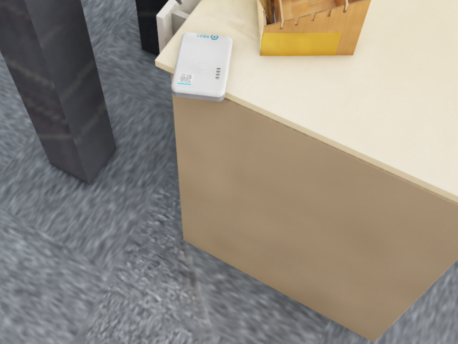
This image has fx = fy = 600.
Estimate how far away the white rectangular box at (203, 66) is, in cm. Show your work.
Actual span ≈ 8.7 cm
Edges: (175, 62), (228, 70)
Span in the image = √((228 − 175)² + (70 − 62)²) = 54 px
Distance = focal length × actual span ÷ span in the image = 600 × 8.7 ÷ 54 = 96.7 cm
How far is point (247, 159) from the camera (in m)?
1.10
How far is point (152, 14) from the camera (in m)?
1.80
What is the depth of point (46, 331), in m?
1.52
